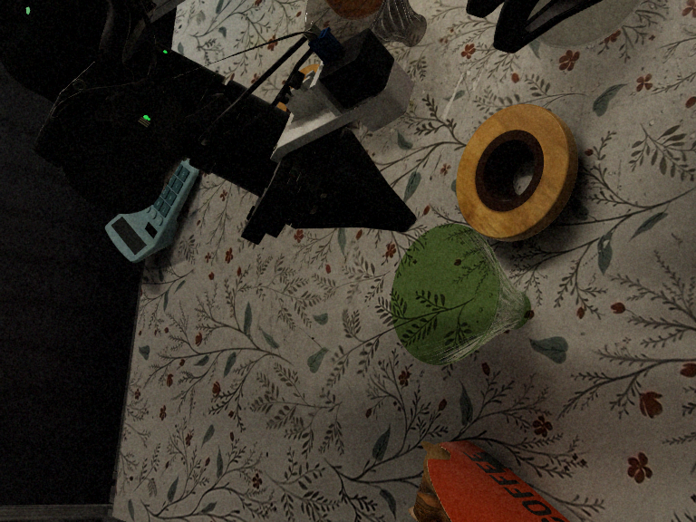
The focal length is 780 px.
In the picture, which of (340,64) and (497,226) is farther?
(497,226)

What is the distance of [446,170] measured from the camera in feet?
2.142

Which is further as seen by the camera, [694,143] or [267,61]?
[267,61]

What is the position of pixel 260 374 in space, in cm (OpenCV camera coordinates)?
(-9.0, 11.7, 80.0)

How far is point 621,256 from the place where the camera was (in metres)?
0.517

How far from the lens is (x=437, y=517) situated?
461 mm

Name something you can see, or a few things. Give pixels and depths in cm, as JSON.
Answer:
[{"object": "wooden ring stand", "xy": [509, 140], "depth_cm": 57.2}, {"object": "transparent green vessel", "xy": [451, 266], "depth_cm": 55.9}]

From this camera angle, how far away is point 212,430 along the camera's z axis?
84.8 centimetres

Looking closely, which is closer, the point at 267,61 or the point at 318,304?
the point at 318,304

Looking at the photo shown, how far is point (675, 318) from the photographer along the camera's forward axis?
0.482 metres

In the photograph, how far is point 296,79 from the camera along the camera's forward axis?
0.458 metres

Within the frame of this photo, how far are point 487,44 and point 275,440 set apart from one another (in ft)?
1.373

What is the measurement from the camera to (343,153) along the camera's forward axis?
49.7cm

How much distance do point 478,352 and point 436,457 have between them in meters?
0.100

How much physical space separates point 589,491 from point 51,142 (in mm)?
391

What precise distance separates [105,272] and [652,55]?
2.660ft

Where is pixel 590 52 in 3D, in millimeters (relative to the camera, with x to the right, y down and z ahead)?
(176, -152, 565)

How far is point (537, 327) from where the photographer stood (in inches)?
21.92
